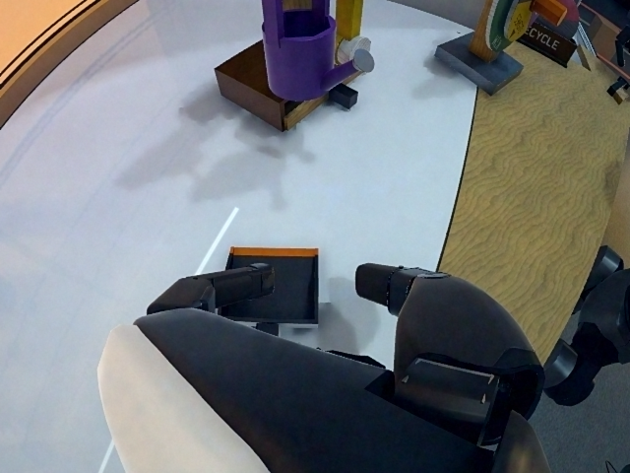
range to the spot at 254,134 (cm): 27
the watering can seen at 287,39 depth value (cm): 14
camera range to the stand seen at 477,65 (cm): 30
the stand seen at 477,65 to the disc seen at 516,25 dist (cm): 7
